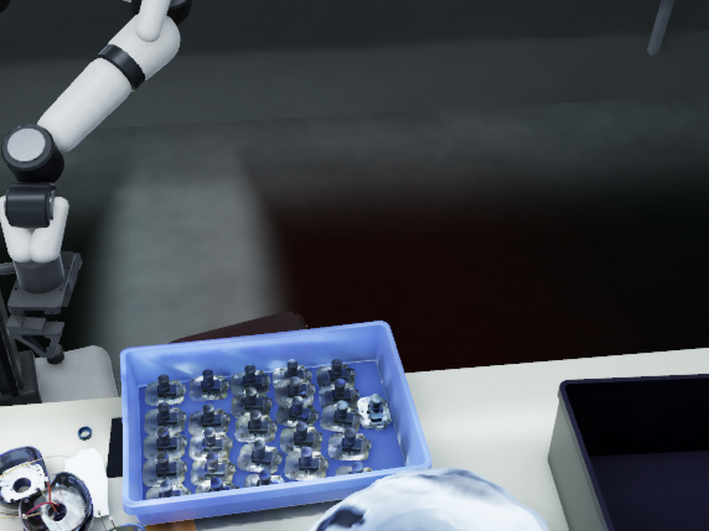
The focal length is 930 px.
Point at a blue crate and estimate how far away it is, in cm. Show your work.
Position in the image: (409, 443)
Endpoints: (122, 438), (412, 399)
Span in pixels = √((412 - 122)² + (438 - 399)²) = 293 px
Real span ≈ 39.2 cm
Depth = focal length · real span / span in pixels = 930 · 39.2 / 293 = 124.4 cm
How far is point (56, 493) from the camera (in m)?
1.161
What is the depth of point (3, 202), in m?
1.133
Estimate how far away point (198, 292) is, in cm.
256.2
